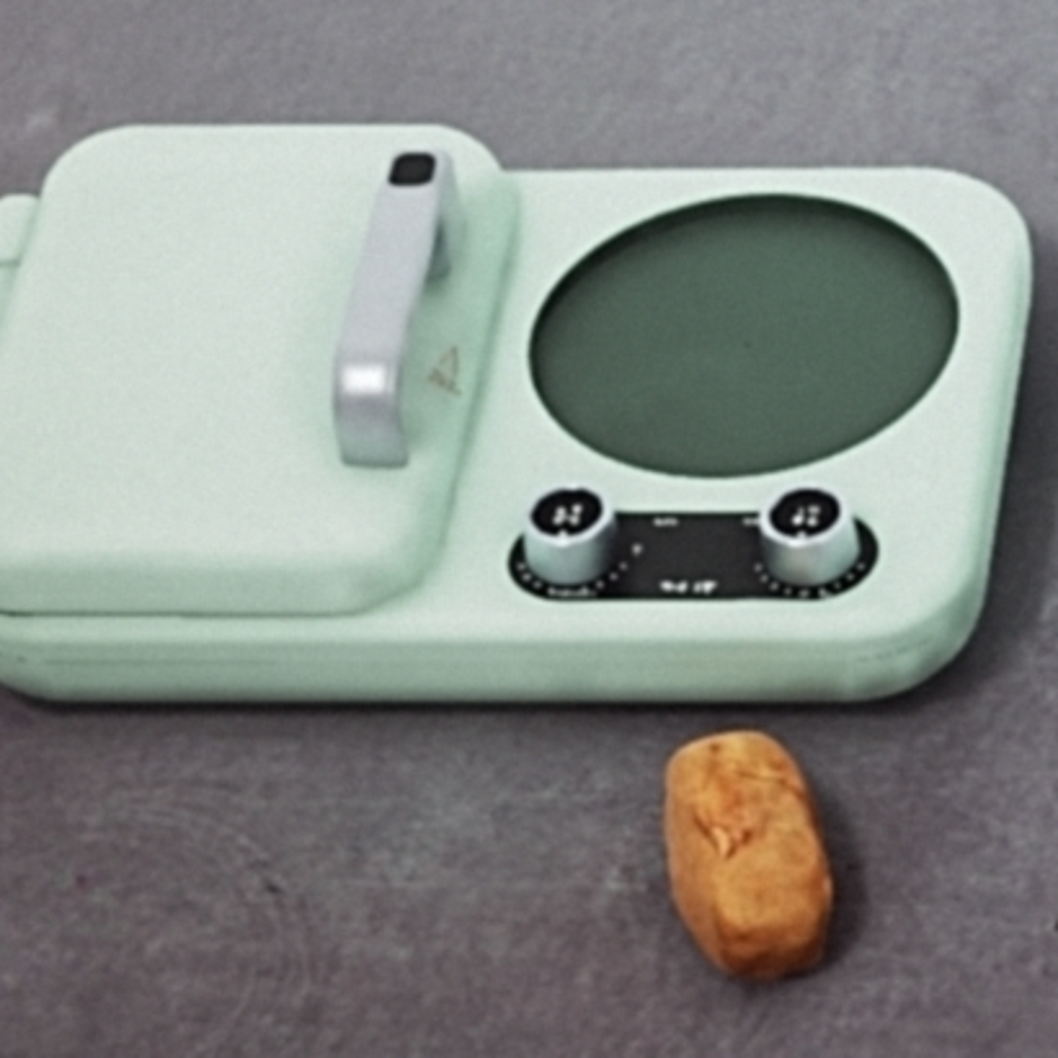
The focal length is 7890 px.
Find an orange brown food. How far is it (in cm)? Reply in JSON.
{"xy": [759, 827], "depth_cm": 268.4}
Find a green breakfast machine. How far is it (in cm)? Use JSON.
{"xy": [504, 383], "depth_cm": 285.8}
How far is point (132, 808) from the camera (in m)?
2.785
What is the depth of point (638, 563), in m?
2.777
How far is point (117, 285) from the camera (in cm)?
286.8
